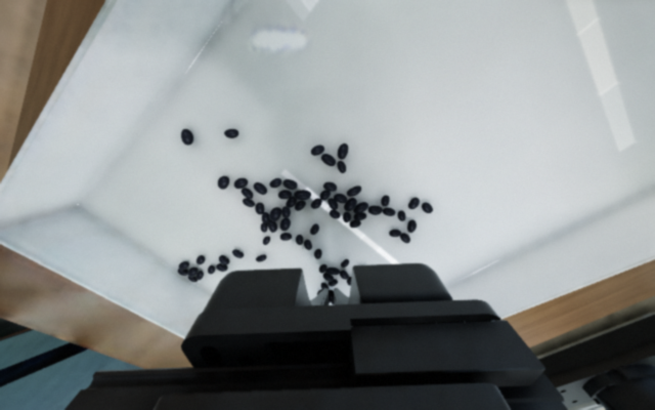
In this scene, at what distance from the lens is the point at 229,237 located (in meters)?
0.15

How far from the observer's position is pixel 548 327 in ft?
0.69

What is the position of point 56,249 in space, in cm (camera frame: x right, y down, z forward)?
(-16.4, 2.7, 12.4)

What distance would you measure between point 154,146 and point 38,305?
21.6 cm

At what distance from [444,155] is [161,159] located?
0.562 feet

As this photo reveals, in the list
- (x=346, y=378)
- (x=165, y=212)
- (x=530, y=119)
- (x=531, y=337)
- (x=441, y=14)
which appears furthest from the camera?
(x=531, y=337)

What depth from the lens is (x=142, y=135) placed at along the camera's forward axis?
117 millimetres

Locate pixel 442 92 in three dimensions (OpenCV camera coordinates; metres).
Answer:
(0.061, -0.059, 0.108)

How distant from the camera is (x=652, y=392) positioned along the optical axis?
19.2cm

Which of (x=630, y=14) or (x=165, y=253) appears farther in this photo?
(x=165, y=253)

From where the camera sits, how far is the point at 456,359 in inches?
1.28

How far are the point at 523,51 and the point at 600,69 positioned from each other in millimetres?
43

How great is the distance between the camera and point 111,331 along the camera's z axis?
0.20 meters

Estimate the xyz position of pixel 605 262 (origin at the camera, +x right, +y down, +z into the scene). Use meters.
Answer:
(0.177, 0.037, 0.130)

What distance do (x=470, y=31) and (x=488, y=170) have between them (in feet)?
0.25

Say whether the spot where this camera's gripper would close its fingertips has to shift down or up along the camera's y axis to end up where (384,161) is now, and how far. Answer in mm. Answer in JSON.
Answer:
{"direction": "up", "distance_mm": 93}

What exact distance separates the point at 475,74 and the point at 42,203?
25.0 centimetres

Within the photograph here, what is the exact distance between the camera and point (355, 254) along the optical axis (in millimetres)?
159

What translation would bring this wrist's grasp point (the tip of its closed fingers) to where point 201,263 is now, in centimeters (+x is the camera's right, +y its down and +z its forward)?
(-9.9, -2.1, 0.1)

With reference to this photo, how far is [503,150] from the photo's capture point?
0.12 meters

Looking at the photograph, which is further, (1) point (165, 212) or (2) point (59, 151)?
(1) point (165, 212)

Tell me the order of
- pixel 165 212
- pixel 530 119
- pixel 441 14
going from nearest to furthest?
pixel 441 14 → pixel 530 119 → pixel 165 212

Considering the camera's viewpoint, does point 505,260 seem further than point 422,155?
Yes

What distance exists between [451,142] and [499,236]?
87 millimetres

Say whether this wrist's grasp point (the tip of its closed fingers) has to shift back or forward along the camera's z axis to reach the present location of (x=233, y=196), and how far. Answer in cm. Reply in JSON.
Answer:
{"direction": "back", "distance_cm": 2.0}

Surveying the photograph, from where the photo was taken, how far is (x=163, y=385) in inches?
1.42

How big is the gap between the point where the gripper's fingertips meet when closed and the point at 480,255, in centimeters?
12.1
